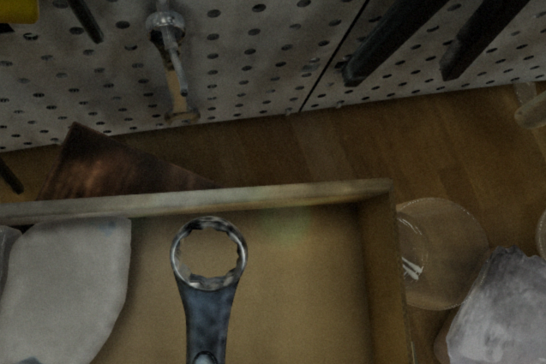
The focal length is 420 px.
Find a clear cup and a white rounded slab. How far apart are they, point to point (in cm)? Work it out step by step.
Clear cup: at (436, 229), depth: about 38.1 cm
White rounded slab: at (65, 258), depth: about 23.4 cm
Difference in the image plane: about 28.2 cm
Depth difference = 38.1 - 23.4 = 14.7 cm
Distance = sqrt(difference in the image plane^2 + depth difference^2) = sqrt(28.2^2 + 14.7^2) = 31.8 cm
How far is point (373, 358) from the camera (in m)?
0.26
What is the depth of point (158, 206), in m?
0.22
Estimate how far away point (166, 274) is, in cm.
26.0
